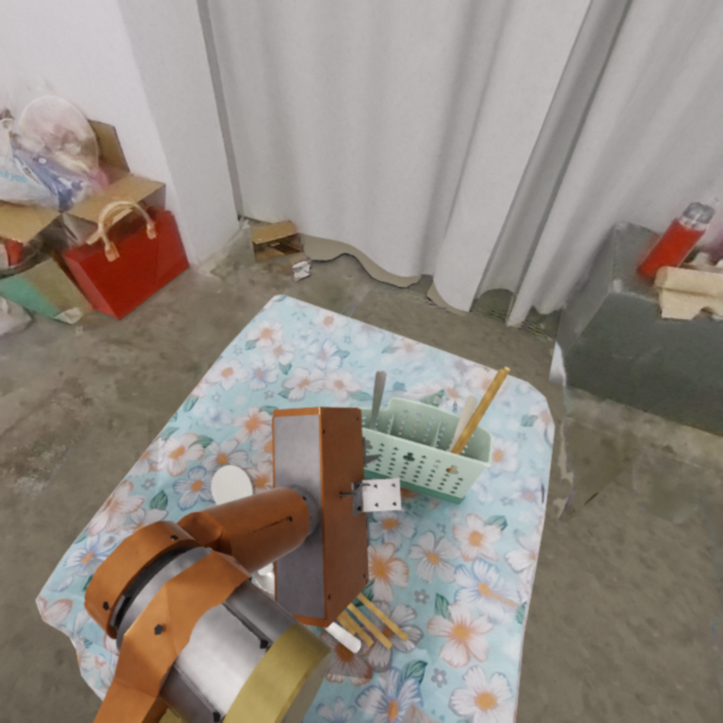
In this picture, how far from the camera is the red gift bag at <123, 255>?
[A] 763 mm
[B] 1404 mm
B
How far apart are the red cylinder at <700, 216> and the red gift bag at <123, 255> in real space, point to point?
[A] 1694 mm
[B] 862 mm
A
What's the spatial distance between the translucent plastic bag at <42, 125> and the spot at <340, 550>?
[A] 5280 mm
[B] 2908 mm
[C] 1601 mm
C
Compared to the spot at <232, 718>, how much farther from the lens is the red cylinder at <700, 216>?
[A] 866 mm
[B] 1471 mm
A
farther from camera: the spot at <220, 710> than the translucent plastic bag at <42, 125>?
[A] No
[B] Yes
A
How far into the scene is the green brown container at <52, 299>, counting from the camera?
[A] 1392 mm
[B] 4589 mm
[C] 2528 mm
A
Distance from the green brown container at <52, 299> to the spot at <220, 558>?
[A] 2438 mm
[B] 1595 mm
B
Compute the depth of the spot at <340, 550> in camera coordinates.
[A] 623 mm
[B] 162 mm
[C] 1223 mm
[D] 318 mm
D
